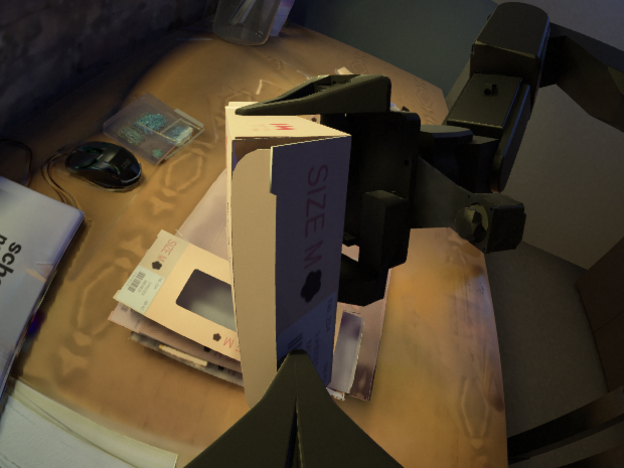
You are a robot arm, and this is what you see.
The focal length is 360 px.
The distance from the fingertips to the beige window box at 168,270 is 10.4 inches.
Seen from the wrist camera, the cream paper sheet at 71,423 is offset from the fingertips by 9.3 inches left.
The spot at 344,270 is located 5.1 inches from the end effector's fingertips.
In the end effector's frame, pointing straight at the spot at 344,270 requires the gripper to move down.
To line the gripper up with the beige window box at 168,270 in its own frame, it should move 5.3 inches left and 3.3 inches down.
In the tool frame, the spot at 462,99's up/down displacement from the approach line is 2.9 inches up.
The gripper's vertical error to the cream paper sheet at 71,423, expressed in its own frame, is 7.9 inches down.
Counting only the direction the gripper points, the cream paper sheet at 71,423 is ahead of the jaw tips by 3.6 inches.
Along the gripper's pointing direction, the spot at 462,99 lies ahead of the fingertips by 11.2 inches.
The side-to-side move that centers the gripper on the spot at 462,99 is 6.8 inches right.
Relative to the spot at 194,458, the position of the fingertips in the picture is higher.
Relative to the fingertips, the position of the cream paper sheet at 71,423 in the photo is lower.
